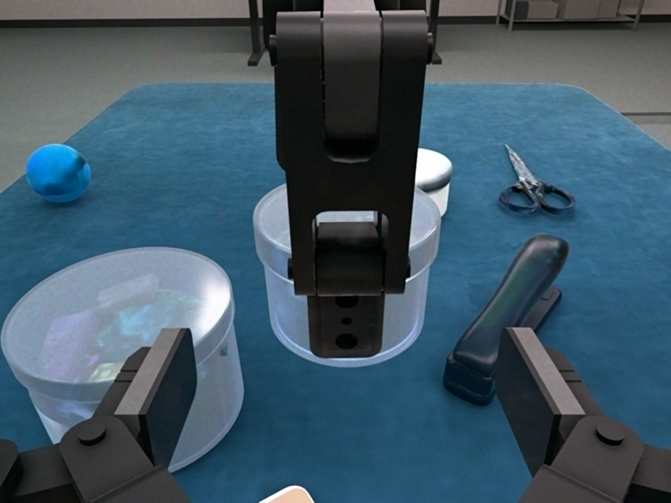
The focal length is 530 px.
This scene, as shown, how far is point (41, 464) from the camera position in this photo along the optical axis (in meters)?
0.104

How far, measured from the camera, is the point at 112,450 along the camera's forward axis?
10.0 cm

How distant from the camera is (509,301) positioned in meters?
0.294

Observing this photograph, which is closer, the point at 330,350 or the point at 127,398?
the point at 127,398

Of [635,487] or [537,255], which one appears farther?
[537,255]

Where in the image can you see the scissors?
[523,172]

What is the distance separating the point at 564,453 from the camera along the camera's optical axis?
99 mm

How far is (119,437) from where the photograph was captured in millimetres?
103

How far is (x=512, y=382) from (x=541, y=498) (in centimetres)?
5.4

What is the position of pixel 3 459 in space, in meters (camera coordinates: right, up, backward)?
(-0.061, -0.038, -0.098)

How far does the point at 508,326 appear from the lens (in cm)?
28.3

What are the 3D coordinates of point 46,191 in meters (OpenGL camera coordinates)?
(-0.253, 0.052, -0.463)

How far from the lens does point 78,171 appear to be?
0.470 m

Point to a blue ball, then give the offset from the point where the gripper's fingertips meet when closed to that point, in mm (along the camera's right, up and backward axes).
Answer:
[64, 167], offset (-238, 99, -306)

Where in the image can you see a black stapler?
(466, 373)

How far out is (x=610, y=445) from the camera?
10.1cm

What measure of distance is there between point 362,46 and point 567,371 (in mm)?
94

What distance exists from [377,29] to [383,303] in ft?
0.275

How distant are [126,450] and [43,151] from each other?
0.437m

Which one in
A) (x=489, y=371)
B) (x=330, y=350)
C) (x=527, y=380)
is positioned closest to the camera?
(x=527, y=380)
